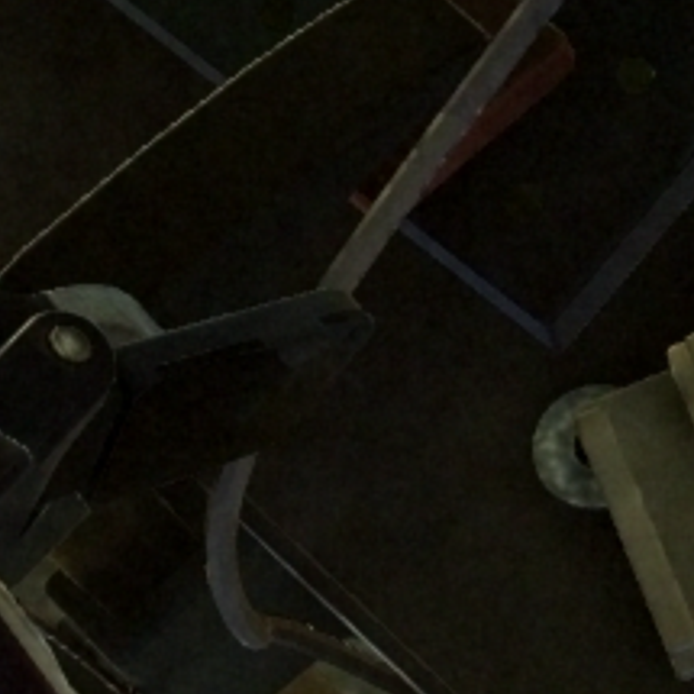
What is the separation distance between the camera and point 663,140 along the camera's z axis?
0.408 meters

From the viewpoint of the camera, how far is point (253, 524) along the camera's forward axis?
1.366ft

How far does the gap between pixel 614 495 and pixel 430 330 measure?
44 mm

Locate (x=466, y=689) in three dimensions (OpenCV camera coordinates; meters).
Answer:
(0.017, 0.049, 0.399)

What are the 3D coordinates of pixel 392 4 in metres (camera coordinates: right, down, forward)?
(0.007, -0.050, 0.407)

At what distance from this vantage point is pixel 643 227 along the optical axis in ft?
1.340

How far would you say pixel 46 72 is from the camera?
45.2 centimetres

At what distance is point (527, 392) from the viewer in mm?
413

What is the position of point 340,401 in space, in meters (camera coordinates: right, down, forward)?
(-0.001, 0.008, 0.419)

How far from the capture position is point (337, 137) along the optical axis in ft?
1.291

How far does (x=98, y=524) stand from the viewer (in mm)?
426

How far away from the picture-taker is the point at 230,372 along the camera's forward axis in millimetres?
315

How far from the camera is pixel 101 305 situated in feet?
1.037
